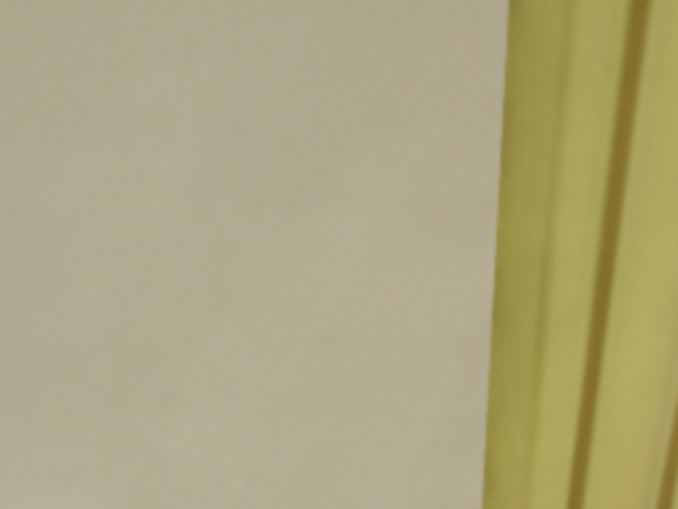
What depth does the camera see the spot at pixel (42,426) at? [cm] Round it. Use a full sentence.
Looking through the camera, the spot at pixel (42,426) is about 22 centimeters away.
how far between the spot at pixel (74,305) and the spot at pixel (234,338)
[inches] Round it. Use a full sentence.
In the real scene, the spot at pixel (74,305) and the spot at pixel (234,338) are separated by 1 inch, point to point.
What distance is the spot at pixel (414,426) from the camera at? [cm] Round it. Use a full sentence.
Relative to the camera, the spot at pixel (414,426) sits at a depth of 22 centimeters.
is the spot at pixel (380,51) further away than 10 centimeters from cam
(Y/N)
Y
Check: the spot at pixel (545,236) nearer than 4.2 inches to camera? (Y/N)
N
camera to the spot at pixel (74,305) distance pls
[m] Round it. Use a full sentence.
In this image, the depth of the spot at pixel (74,305) is roughly 0.20 meters.
